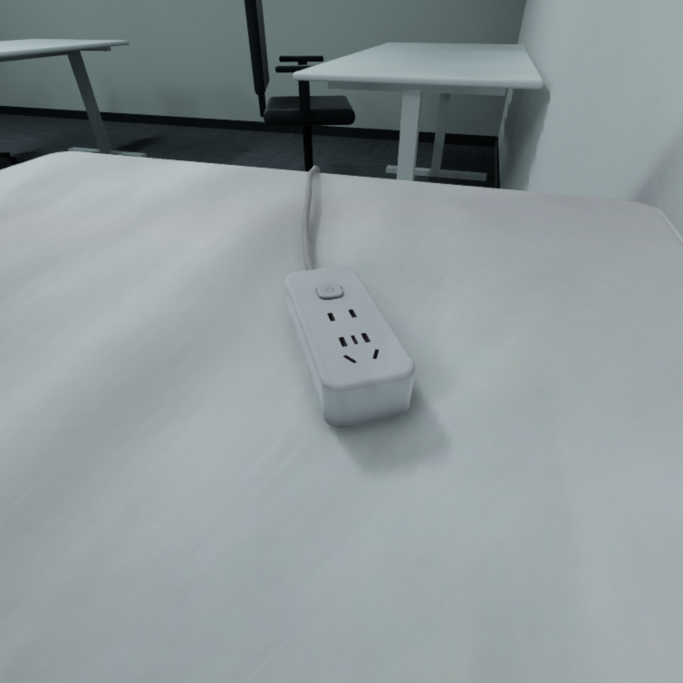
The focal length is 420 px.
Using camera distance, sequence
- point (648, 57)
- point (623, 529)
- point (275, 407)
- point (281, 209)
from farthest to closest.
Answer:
point (648, 57) → point (281, 209) → point (275, 407) → point (623, 529)

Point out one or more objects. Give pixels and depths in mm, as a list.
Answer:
- power strip cord (306, 232): 378 mm
- white power strip (347, 382): 201 mm

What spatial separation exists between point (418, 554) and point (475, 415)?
8.3 cm

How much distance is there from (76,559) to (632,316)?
34.9 centimetres

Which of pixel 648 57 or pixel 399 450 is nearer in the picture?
pixel 399 450

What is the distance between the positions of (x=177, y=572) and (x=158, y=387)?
0.361ft

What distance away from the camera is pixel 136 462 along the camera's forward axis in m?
0.202

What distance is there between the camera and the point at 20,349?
270 millimetres

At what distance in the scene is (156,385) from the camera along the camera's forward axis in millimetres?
244

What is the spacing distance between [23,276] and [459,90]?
145.5 centimetres

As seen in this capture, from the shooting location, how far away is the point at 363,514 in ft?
0.592

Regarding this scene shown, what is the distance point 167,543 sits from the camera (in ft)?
0.561

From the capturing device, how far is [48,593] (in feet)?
0.514

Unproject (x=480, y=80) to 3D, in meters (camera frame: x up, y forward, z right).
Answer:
(0.799, 1.295, 0.425)

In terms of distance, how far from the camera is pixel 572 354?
0.863ft

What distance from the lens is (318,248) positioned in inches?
15.00

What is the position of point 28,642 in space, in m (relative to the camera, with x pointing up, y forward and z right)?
(-0.103, 0.145, -0.107)

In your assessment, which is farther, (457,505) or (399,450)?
(399,450)
